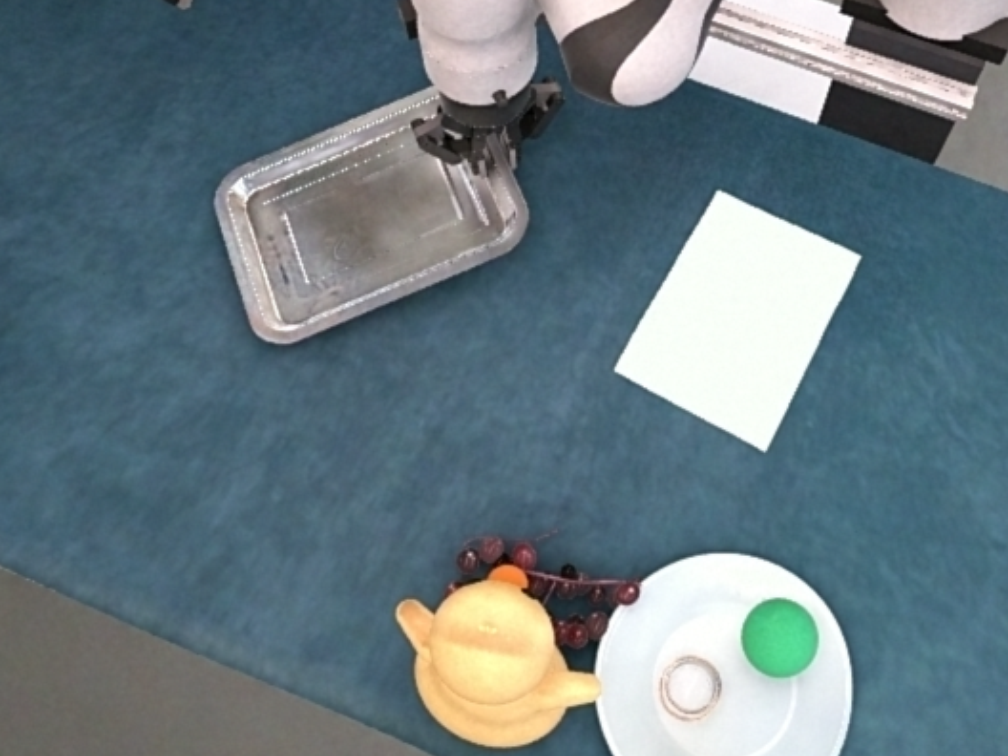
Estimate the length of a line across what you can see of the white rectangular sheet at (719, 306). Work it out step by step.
Physical size ≈ 14.7 cm
Opposite edges: (666, 280), (812, 353)
Apparent size = √((812 − 666)² + (353 − 280)²) = 163 px
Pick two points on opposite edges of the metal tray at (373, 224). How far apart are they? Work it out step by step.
Physical size ≈ 26.0 cm
Opposite edges: (233, 268), (505, 155)
Apparent size = √((505 − 233)² + (268 − 155)²) = 295 px
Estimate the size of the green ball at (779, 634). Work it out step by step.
Physical size ≈ 5.9 cm
Opposite edges: (779, 597), (779, 677)
Apparent size = 677 − 597 = 80 px
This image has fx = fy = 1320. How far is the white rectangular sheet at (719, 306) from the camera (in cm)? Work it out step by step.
Depth = focal length × physical size / apparent size = 1320 × 14.7 / 163 = 119.0 cm
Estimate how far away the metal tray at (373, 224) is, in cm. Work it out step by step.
Depth = focal length × physical size / apparent size = 1320 × 26.0 / 295 = 116.3 cm
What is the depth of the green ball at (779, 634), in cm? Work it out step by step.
Depth = focal length × physical size / apparent size = 1320 × 5.9 / 80 = 97.4 cm
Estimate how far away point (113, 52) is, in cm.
127.7
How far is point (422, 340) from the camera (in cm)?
116.5
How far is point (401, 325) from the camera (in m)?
1.170
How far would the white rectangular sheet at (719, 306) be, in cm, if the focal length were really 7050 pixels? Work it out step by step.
Depth = focal length × physical size / apparent size = 7050 × 14.7 / 163 = 635.8 cm
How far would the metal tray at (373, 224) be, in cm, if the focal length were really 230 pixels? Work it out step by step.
Depth = focal length × physical size / apparent size = 230 × 26.0 / 295 = 20.3 cm
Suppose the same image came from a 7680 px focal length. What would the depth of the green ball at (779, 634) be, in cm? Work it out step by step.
Depth = focal length × physical size / apparent size = 7680 × 5.9 / 80 = 566.4 cm
